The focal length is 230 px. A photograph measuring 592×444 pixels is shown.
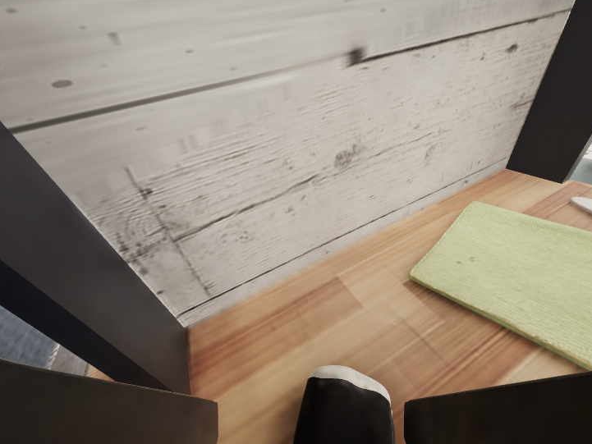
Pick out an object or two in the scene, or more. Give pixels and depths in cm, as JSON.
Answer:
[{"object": "green cloth", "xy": [577, 268], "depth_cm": 12.5}]

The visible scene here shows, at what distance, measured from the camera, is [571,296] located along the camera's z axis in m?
0.113

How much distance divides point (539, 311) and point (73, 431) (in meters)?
0.173

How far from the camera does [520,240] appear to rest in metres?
0.147

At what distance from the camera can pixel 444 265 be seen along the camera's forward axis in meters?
0.142

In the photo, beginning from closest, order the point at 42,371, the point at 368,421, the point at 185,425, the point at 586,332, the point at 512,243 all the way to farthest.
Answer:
the point at 42,371, the point at 185,425, the point at 368,421, the point at 586,332, the point at 512,243

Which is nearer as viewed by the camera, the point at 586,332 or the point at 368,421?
the point at 368,421

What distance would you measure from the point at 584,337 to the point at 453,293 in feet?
0.167

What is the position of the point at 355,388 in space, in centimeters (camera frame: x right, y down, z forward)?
(2.2, 6.1, 8.1)

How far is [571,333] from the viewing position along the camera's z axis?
0.100 metres

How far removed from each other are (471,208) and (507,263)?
0.060 meters

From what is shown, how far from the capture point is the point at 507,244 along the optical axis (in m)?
0.147

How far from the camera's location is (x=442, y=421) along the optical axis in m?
0.048

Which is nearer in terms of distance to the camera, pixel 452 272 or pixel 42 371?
pixel 42 371

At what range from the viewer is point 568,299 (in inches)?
4.41

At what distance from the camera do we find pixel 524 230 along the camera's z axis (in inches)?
6.05

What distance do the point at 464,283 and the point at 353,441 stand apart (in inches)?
4.17

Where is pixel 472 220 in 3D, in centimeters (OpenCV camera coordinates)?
(13.6, 0.0, 17.0)
